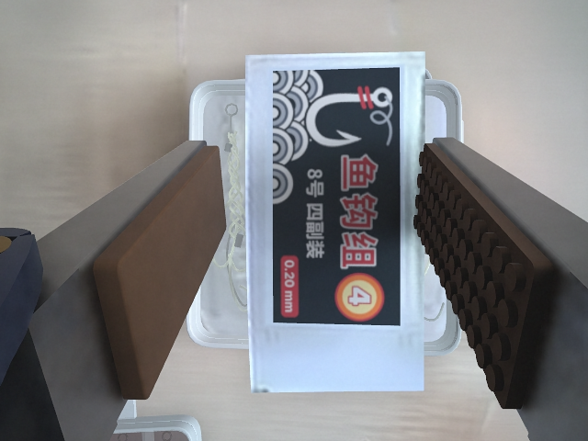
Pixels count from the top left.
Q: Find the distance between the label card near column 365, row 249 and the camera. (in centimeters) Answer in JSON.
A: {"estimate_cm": 10.4}
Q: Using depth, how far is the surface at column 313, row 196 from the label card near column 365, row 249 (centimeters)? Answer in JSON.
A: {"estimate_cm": 1.7}
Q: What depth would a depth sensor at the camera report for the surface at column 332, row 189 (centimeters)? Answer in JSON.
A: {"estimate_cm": 10.5}
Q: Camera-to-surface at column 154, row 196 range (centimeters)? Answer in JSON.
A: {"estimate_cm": 6.7}
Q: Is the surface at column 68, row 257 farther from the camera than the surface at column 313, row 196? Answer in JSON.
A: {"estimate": false}
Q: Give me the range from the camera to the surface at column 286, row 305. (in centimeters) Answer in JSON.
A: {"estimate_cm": 10.7}
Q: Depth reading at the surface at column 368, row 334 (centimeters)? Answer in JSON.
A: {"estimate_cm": 10.5}
